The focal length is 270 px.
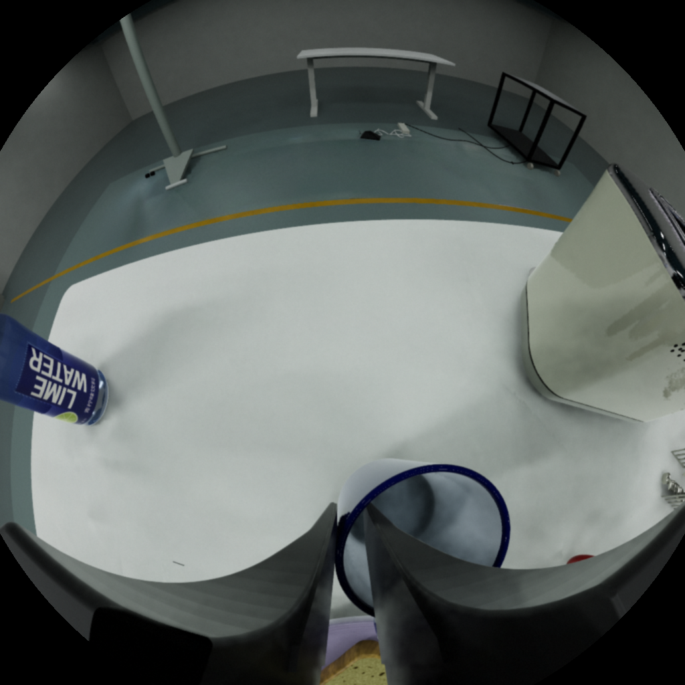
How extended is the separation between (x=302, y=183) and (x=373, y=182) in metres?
0.466

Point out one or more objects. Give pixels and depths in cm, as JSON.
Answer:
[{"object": "blue drink bottle", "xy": [76, 387], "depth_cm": 17.2}]

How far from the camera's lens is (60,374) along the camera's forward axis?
15.3 centimetres

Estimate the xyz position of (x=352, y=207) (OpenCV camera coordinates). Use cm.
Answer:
(5.7, -79.0, 144.2)

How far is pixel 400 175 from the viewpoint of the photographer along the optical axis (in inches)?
62.41

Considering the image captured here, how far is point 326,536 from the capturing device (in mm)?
62

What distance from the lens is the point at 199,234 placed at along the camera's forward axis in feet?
4.635

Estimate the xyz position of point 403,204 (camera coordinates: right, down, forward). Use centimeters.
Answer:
(36.3, -82.9, 145.1)

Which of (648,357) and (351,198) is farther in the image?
(351,198)

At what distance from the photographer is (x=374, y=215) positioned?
1.407 meters

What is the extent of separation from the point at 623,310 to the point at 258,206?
1754mm

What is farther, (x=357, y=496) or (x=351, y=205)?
(x=351, y=205)

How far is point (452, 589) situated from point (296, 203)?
5.647 ft

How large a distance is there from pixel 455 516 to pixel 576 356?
5.66 inches

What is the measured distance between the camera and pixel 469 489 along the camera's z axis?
101 millimetres

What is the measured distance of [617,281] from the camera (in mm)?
100

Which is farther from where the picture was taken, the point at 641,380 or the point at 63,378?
the point at 63,378

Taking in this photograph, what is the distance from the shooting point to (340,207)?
1.442m
